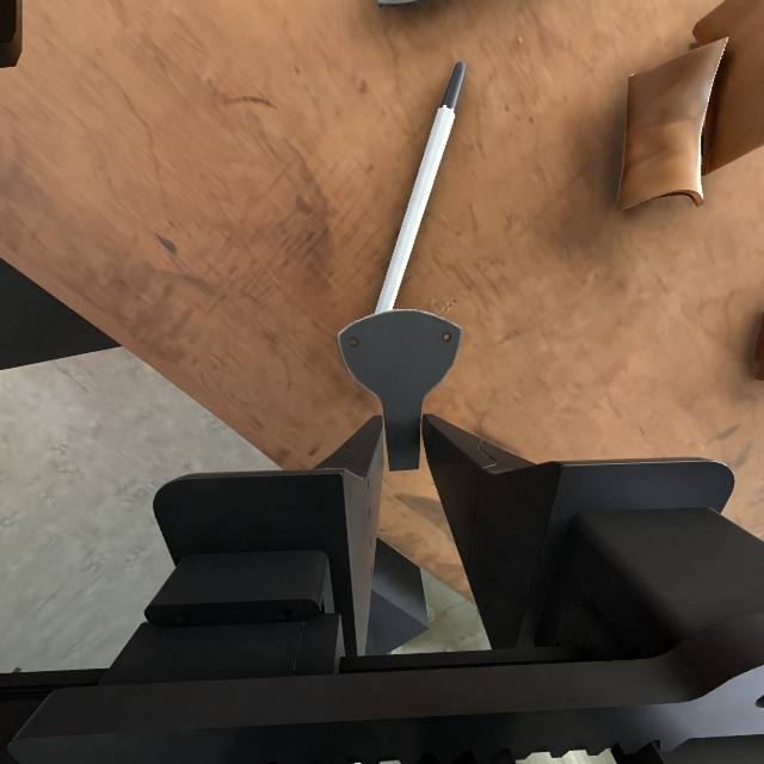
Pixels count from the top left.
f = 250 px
how should u move the fingers to reach the curled brown leather near (667, 104) (side, height, depth)
Move the gripper 4.3 in to the right, 5.1 in up and 1.1 in forward.
How far must the arm move sideways so the gripper is aligned with the white marker pen near (411, 216)?
0.3 in to the right, more or less.
What's the distance to the white marker pen near (411, 216) from the camera position?
Somewhere near 4.7 in.
